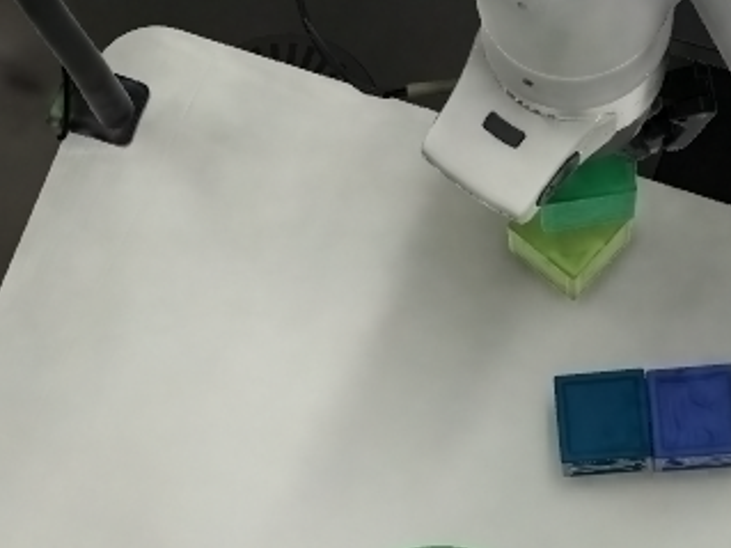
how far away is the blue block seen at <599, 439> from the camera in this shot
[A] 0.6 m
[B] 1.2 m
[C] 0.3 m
[B] 1.2 m
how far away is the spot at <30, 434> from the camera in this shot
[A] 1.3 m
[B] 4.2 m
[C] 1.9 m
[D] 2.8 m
[A] 1.3 m
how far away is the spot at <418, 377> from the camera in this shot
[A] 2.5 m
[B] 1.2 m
[B] 1.2 m
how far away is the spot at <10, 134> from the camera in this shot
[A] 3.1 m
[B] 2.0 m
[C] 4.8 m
[B] 2.0 m
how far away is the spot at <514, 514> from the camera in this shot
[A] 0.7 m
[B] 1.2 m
[B] 1.2 m
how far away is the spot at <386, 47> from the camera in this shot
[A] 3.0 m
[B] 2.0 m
[B] 2.0 m
